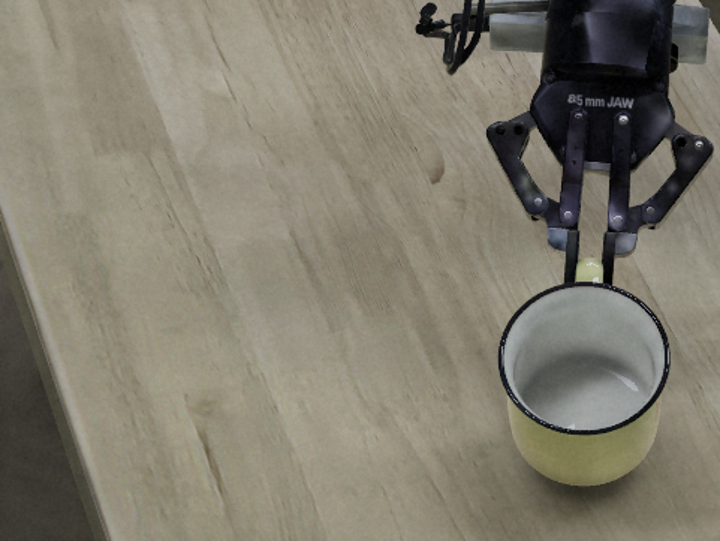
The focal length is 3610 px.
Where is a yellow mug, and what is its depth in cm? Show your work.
Position in the image: (593, 420)
Endpoints: (515, 311), (651, 447)
Size in the image = sqrt((651 - 515)^2 + (447 - 311)^2) = 192 px
True size: about 11.2 cm
Depth = focal length * true size / size in the image = 3610 * 11.2 / 192 = 210.6 cm
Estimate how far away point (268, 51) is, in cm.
240.1
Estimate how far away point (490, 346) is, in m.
2.179
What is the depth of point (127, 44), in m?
2.397
